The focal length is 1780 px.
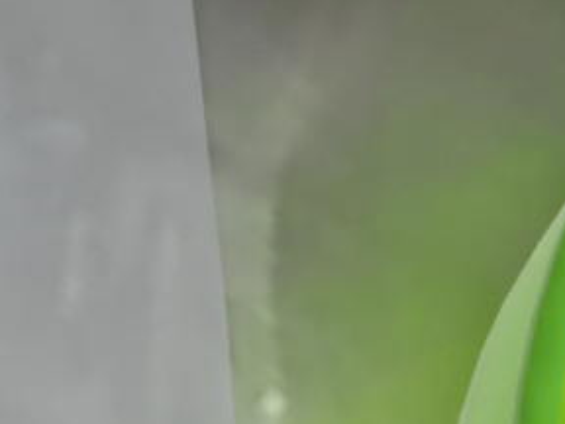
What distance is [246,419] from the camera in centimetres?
18.7

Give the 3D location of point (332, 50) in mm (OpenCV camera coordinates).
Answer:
(5, -18, 199)

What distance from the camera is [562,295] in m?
0.123

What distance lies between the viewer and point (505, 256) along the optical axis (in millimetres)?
198

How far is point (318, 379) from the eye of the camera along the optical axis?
19.0 centimetres

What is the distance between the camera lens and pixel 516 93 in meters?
0.203

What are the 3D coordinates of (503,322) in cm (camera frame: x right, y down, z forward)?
(1.8, 0.9, 14.4)

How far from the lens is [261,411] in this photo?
0.187 m

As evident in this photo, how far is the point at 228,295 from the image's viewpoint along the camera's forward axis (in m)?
0.189

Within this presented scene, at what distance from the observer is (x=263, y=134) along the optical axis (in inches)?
7.67

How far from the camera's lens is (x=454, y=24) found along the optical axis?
20.3cm

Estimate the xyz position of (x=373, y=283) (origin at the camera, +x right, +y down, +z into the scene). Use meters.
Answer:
(0.010, 0.008, 0.194)
